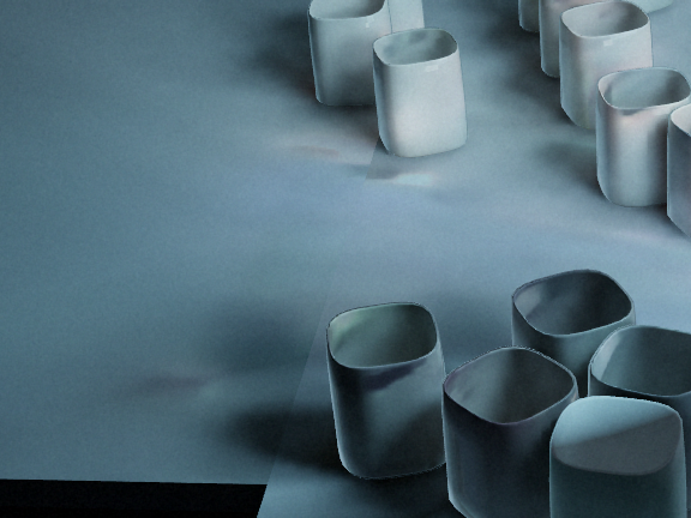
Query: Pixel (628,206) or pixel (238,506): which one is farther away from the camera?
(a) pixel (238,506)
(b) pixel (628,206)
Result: (b) pixel (628,206)
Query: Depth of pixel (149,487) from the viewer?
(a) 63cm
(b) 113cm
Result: (b) 113cm
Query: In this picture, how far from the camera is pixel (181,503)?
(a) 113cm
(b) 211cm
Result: (a) 113cm
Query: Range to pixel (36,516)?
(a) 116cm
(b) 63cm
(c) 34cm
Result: (a) 116cm
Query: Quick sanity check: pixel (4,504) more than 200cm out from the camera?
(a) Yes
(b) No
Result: (b) No
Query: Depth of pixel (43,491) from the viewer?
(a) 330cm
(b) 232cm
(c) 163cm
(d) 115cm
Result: (d) 115cm
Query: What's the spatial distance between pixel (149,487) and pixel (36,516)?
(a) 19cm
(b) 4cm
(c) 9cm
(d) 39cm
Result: (c) 9cm
